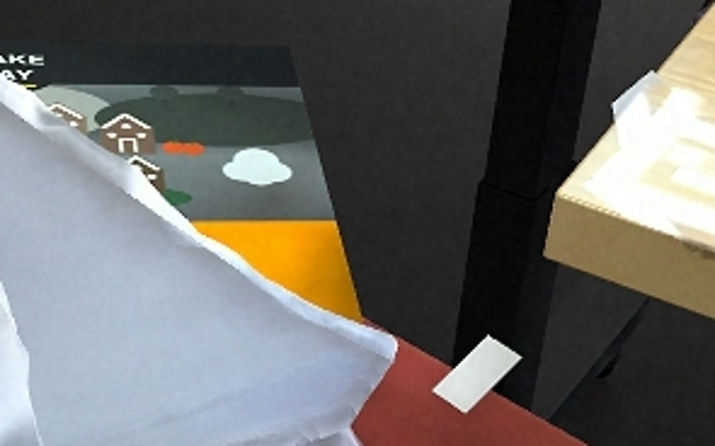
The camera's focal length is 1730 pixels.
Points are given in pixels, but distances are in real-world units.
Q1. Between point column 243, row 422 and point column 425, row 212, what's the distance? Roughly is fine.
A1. 1.4 m.

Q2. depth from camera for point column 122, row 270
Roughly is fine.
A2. 0.5 m.

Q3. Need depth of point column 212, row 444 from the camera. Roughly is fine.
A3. 0.6 m.

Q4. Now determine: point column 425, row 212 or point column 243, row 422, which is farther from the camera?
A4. Point column 425, row 212.

